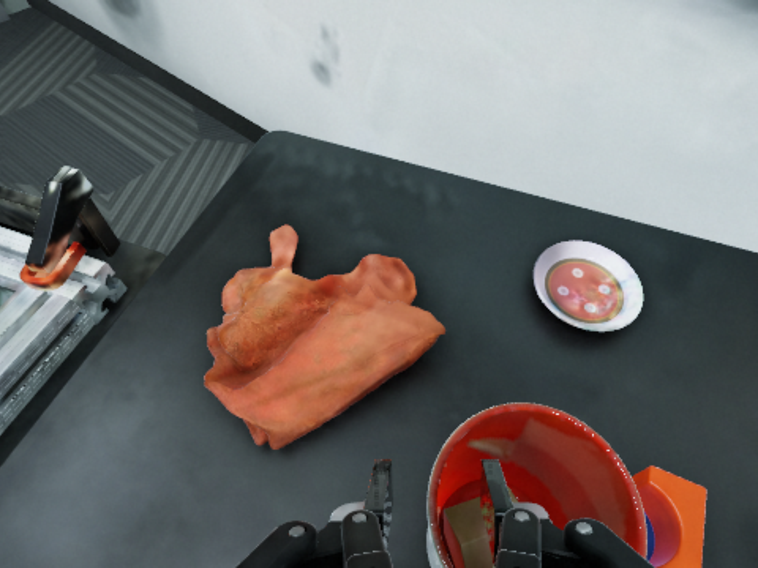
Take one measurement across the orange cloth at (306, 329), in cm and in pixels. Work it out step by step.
Real size ≈ 15.4 cm
Edges: (222, 402), (390, 257)
Size in pixels = √((390 − 222)² + (402 − 257)²) = 222 px
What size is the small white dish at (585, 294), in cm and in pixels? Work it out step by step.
Real size ≈ 8.7 cm
Edges: (535, 286), (641, 286)
Size in pixels = 641 − 535 = 106 px
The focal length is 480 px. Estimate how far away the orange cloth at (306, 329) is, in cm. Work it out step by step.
Depth = focal length × real size / size in pixels = 480 × 15.4 / 222 = 33.3 cm
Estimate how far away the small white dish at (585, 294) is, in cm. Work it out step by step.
Depth = focal length × real size / size in pixels = 480 × 8.7 / 106 = 39.4 cm
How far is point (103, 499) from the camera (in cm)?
28.7
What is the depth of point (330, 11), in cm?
107.2
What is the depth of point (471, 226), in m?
0.434
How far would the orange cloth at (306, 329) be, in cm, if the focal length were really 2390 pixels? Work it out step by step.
Depth = focal length × real size / size in pixels = 2390 × 15.4 / 222 = 165.8 cm
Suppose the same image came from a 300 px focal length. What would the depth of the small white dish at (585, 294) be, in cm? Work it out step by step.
Depth = focal length × real size / size in pixels = 300 × 8.7 / 106 = 24.6 cm
